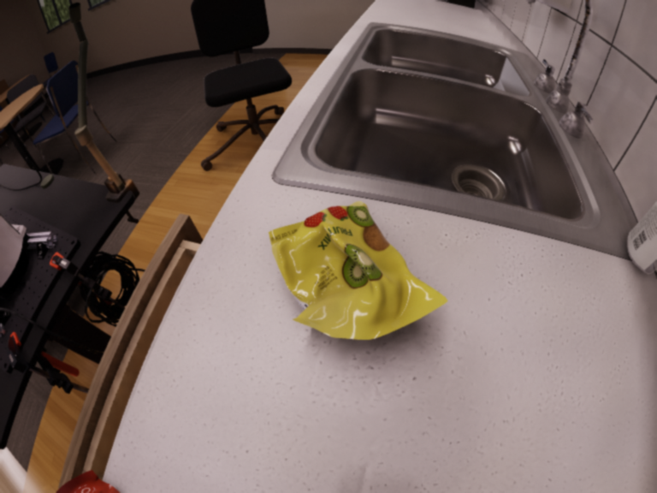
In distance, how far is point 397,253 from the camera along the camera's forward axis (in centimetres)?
26.3

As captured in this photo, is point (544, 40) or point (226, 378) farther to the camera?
point (544, 40)

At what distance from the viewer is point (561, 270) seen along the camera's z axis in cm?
28.6

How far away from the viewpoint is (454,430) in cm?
20.6

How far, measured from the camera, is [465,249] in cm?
30.8

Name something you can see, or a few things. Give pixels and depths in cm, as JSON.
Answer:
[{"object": "yellow snack bag", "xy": [360, 300], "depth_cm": 22.5}, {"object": "swivel chair", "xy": [219, 30], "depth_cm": 135.9}]

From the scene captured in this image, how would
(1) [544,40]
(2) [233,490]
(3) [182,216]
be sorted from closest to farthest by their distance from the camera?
(2) [233,490] → (3) [182,216] → (1) [544,40]

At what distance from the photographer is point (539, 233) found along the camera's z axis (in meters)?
0.316

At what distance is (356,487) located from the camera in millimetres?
185

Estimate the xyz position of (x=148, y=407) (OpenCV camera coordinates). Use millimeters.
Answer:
(-164, 147, 219)

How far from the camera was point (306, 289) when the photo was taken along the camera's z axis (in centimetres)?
26.4

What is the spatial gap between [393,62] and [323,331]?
0.958m

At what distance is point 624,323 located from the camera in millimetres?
238

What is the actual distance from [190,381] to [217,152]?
1.631m

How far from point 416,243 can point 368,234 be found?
7.5cm

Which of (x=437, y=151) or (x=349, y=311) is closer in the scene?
(x=349, y=311)

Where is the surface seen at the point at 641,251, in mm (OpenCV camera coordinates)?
(421, 6, 259)

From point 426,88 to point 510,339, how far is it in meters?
0.551
